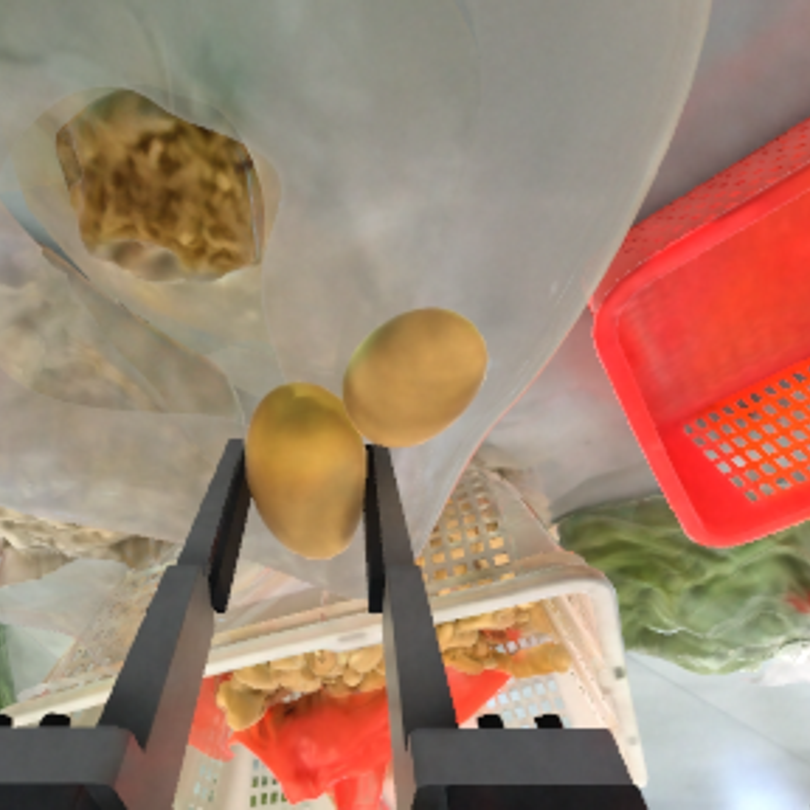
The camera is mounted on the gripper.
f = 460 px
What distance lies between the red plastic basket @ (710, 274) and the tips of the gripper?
34.8 centimetres.
